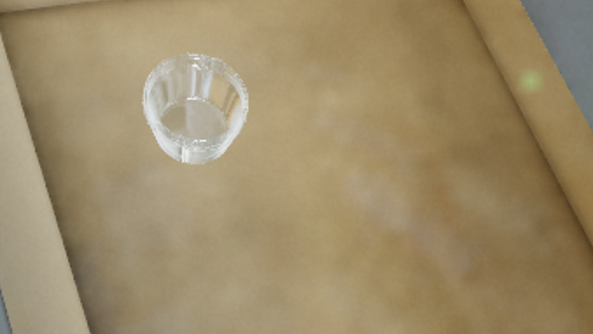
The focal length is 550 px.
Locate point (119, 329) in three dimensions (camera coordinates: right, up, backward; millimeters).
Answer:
(-137, -128, -439)

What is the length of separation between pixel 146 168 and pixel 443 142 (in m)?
0.300

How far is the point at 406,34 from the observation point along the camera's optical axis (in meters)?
0.625

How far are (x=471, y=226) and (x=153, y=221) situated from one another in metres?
0.306

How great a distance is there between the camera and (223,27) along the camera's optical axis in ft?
1.880

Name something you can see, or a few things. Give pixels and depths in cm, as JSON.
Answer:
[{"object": "small clear glass container", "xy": [203, 105], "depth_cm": 52.7}]

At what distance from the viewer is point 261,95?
1.808 ft

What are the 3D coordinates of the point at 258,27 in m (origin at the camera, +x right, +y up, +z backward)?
(-0.038, 0.144, -0.583)

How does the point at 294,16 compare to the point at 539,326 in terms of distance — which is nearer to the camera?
the point at 539,326

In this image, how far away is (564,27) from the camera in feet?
0.813

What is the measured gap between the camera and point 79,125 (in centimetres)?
49.9

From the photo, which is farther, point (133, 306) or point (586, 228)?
point (586, 228)

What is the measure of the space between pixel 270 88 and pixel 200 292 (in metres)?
0.213

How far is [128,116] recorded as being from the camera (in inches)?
20.17

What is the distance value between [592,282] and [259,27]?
0.440m

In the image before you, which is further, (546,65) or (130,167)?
(546,65)

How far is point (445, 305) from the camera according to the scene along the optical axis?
1.650ft

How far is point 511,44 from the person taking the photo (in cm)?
60.8
